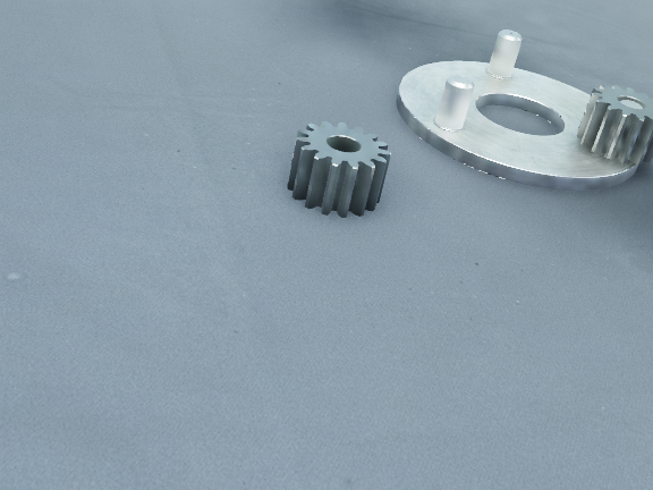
### How far are the silver carrier plate at (454, 117) and the silver gear at (338, 152) from each other? Answer in millimeters. Digits only.
101

### Point (330, 410) from point (150, 20), distance? Answer in millimeters. Digits only.
326

### Depth reading at the silver carrier plate at (454, 117)? Answer in millimeters. Digits only.
481

### Answer this for the image: point (147, 472) closer to the camera than the silver gear at (338, 152)? (Y/N)
Y

### Looking at this photo, would you say point (330, 410) is nearer to the camera than point (18, 204)? (Y/N)
Y

### Can you tell how far point (150, 20) is from the camera? Answer in millimeters. Digits only.
554

